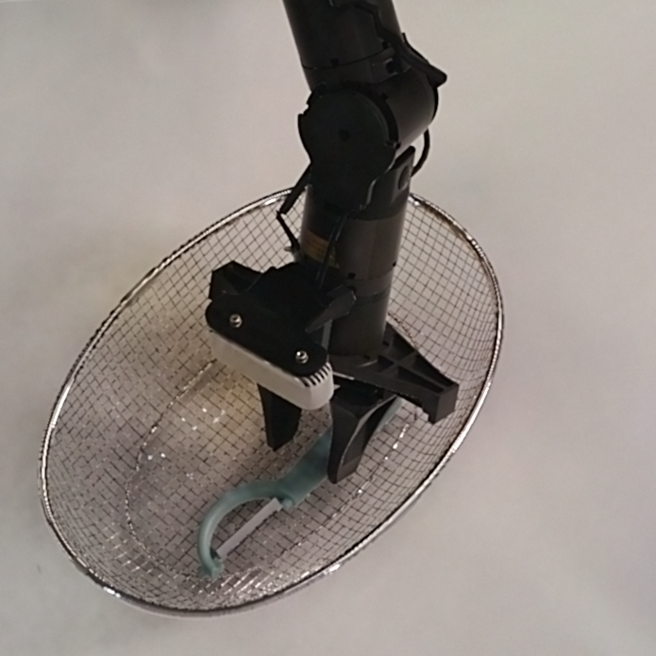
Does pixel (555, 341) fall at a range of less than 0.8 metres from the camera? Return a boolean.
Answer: false
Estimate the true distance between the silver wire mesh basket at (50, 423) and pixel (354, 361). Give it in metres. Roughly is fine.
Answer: Looks like 0.2 metres.
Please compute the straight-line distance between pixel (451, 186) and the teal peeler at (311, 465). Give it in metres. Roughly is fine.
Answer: Roughly 0.2 metres.
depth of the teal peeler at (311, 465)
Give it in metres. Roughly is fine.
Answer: 1.8 metres.
